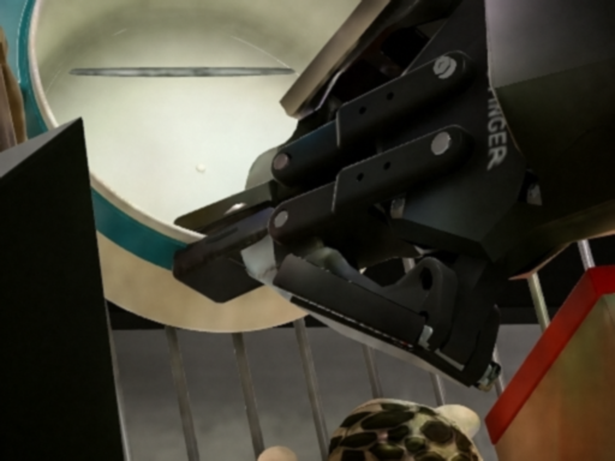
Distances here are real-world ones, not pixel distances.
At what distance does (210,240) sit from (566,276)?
0.92m

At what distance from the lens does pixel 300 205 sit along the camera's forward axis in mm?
661

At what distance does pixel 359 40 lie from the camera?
2.217 feet

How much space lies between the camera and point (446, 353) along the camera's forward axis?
2.025 ft

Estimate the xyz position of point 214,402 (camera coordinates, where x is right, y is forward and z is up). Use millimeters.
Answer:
(-59, 1582, -109)

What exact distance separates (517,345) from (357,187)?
40.69 inches

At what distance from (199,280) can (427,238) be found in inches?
3.34

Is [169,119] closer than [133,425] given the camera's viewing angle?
Yes

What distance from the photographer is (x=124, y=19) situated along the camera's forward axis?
2.577ft

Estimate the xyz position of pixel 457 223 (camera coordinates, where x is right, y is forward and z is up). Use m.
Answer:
(0.037, 0.622, 0.002)

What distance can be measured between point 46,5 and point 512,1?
0.17 meters

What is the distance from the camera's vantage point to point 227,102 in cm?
78.4

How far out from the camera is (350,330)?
64.3 cm

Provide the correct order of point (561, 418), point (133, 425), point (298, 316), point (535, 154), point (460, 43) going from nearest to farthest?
point (535, 154), point (460, 43), point (561, 418), point (298, 316), point (133, 425)

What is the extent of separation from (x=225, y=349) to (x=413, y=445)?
901 millimetres

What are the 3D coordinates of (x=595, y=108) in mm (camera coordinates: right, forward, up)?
(68, 590, 29)

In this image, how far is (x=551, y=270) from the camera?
5.185 ft

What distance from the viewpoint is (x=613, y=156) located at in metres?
0.59

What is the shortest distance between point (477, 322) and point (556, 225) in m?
0.03

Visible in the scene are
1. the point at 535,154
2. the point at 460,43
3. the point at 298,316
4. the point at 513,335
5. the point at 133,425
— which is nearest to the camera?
the point at 535,154

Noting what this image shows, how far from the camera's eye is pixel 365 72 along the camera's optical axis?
2.261 ft

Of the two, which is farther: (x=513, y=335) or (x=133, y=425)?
(x=513, y=335)

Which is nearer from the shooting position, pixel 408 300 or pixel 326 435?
pixel 408 300
